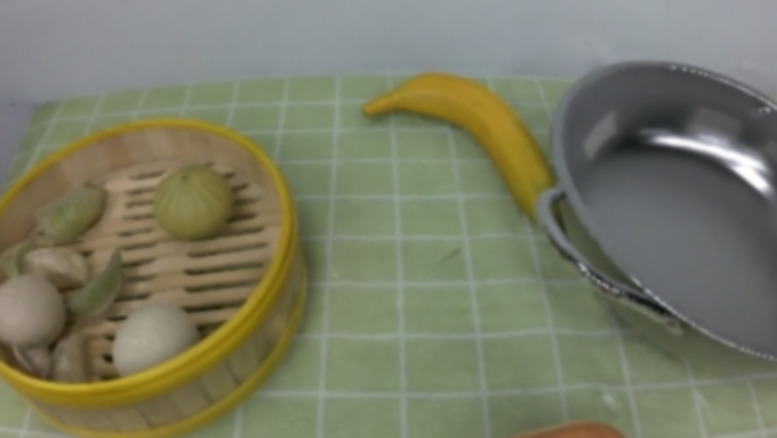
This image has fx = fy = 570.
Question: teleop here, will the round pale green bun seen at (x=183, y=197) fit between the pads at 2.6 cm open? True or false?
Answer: false

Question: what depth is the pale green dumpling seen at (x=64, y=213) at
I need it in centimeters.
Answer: Looks like 36.5 cm.

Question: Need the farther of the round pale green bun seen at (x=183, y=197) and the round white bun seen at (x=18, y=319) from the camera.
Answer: The round pale green bun is more distant.

